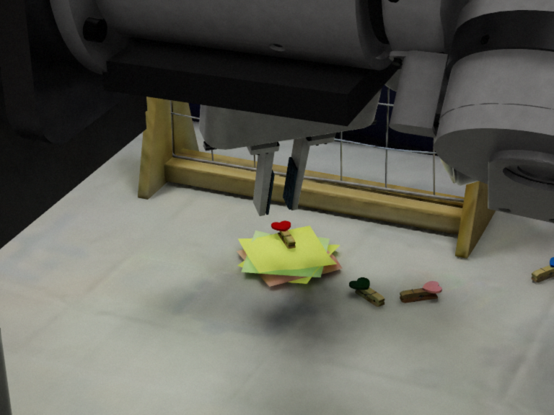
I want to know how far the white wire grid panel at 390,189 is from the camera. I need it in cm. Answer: Approx. 138 cm
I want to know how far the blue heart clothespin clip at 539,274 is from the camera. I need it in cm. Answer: Approx. 126 cm
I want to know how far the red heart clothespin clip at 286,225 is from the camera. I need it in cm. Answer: Approx. 132 cm
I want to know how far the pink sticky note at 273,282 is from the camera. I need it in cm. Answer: Approx. 126 cm
